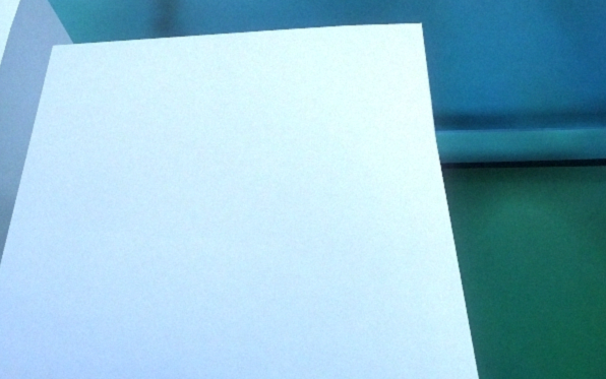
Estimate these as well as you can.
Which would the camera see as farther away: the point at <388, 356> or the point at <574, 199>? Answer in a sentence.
The point at <574, 199> is the more distant one.
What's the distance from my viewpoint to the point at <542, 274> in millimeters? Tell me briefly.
573 millimetres, roughly.
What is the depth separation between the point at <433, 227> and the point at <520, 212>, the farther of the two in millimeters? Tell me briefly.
467 millimetres more distance.
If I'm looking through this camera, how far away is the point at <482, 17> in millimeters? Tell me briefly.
Roughly 738 millimetres from the viewpoint.
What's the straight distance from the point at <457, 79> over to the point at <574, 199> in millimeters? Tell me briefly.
About 148 millimetres apart.
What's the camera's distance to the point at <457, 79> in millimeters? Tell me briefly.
685 millimetres, roughly.
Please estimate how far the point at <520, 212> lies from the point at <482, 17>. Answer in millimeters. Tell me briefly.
Roughly 223 millimetres in a straight line.
